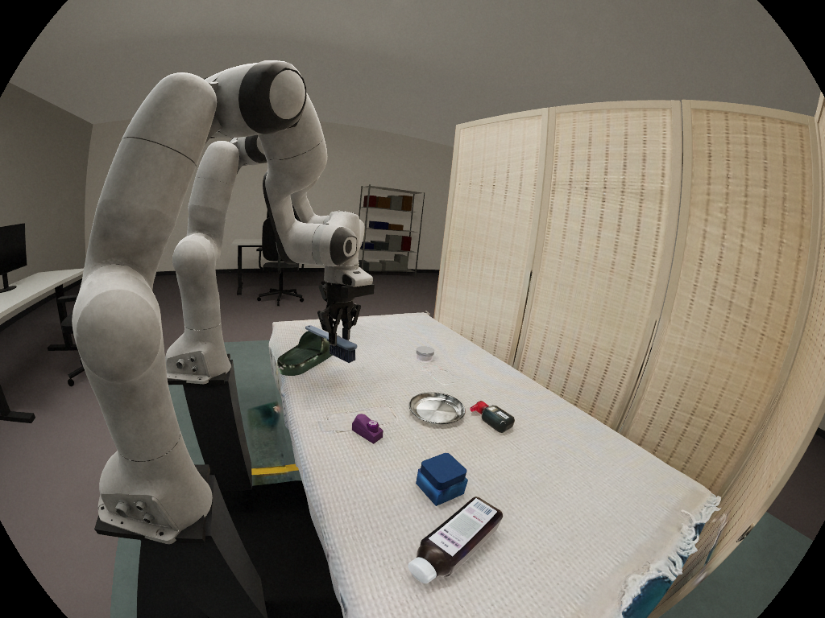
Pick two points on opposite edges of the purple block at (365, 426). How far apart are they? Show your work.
Actual size ≈ 7.1 cm
Opposite edges: (354, 419), (382, 437)
Size in pixels = √((382 − 354)² + (437 − 419)²) = 33 px
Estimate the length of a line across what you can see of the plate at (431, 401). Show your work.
Actual size ≈ 14.1 cm
Opposite edges: (409, 403), (465, 413)
Size in pixels = √((465 − 409)² + (413 − 403)²) = 57 px
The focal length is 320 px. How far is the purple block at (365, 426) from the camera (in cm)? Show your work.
Depth = focal length × actual size ÷ size in pixels = 320 × 7.1 ÷ 33 = 68.8 cm
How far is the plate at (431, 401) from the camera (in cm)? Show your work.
Depth = focal length × actual size ÷ size in pixels = 320 × 14.1 ÷ 57 = 79.2 cm
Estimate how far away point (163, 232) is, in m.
0.286
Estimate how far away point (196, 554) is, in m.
0.327
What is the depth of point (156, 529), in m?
0.285
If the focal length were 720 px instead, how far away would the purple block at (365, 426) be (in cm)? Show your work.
Depth = focal length × actual size ÷ size in pixels = 720 × 7.1 ÷ 33 = 154.9 cm
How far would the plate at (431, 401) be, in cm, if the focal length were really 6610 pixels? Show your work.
Depth = focal length × actual size ÷ size in pixels = 6610 × 14.1 ÷ 57 = 1635.1 cm
